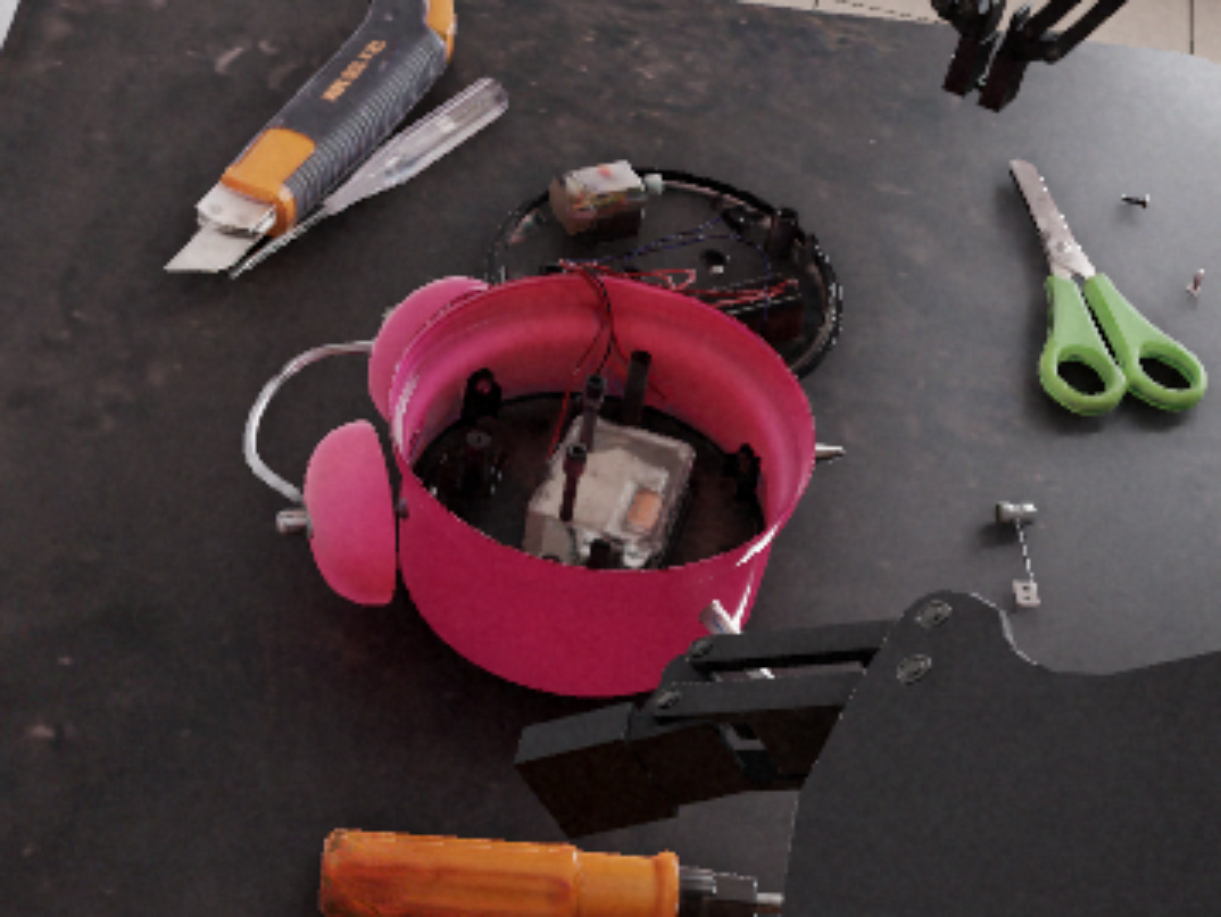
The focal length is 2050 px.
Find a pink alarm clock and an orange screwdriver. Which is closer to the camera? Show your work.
Pink alarm clock: pixel (690, 424), depth ≈ 61.1 cm
Orange screwdriver: pixel (543, 905), depth ≈ 49.6 cm
Compare the depths: 49.6 < 61.1
Closer: orange screwdriver
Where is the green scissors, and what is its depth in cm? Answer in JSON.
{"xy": [1140, 335], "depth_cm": 68.3}
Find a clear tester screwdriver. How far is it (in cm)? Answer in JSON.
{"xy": [400, 151], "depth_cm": 69.6}
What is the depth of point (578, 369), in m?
0.594
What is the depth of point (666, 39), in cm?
78.6
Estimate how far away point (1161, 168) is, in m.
0.763
